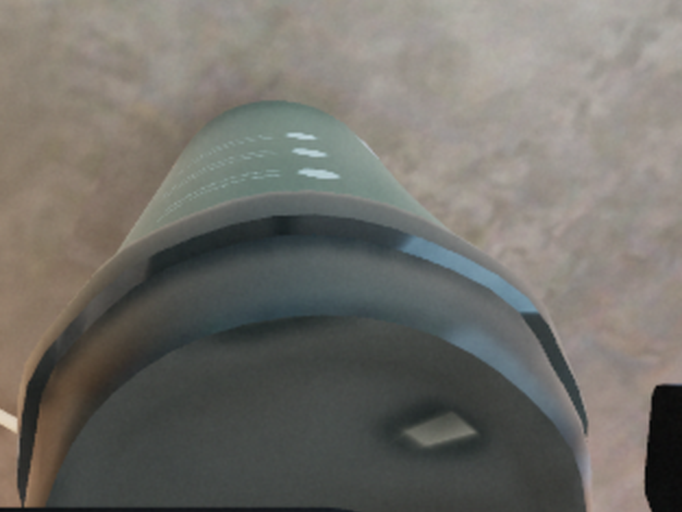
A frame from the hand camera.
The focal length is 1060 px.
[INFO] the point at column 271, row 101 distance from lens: 262 millimeters
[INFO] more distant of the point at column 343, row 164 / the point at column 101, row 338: the point at column 343, row 164
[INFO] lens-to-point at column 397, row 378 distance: 131 millimeters
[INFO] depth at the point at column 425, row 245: 144 millimeters
